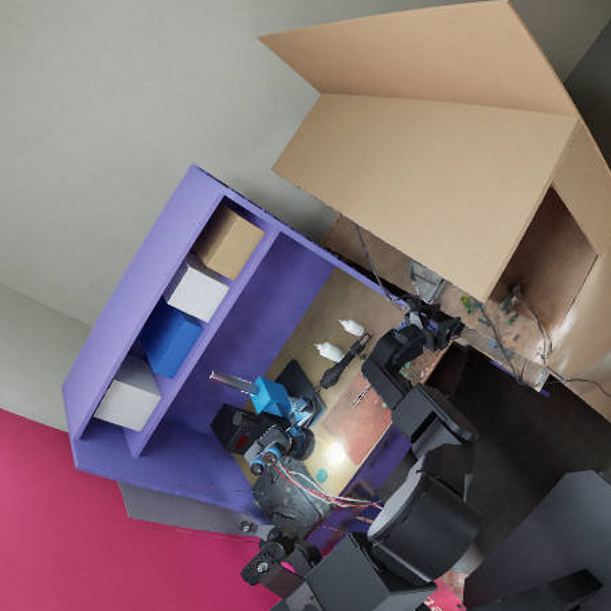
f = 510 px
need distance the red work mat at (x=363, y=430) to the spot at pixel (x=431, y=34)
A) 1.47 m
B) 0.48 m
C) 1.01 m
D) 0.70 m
C)
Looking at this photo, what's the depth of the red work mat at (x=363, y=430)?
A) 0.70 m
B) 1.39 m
B)
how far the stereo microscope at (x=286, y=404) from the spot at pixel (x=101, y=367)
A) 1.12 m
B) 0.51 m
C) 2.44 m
B)
